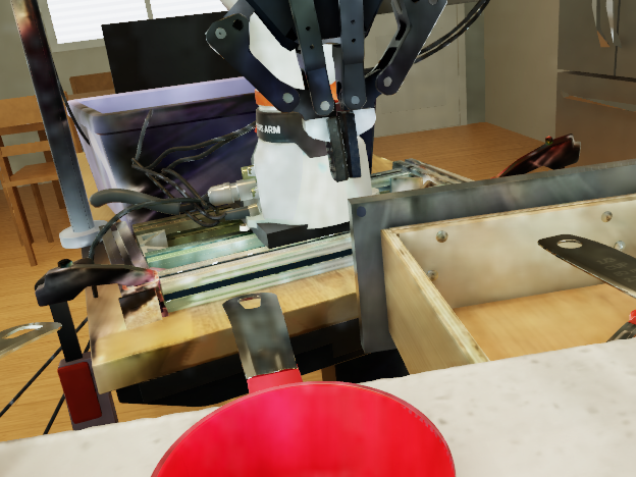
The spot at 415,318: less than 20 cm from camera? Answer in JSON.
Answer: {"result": false}
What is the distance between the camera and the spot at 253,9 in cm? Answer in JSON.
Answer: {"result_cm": 29.9}
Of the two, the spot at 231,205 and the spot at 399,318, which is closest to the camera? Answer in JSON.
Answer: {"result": "spot at 399,318"}
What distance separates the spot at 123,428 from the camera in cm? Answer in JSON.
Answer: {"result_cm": 18.9}
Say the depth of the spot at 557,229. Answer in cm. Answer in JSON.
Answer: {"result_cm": 52.9}
